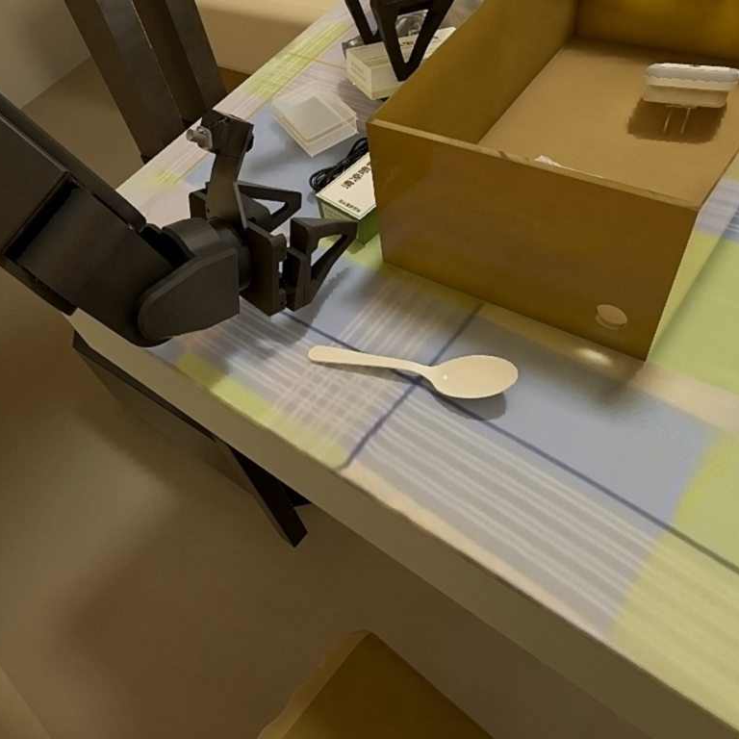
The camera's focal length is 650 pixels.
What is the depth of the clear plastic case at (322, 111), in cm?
64.0
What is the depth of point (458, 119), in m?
0.535
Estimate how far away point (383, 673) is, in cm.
64.3
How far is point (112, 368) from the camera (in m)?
1.249
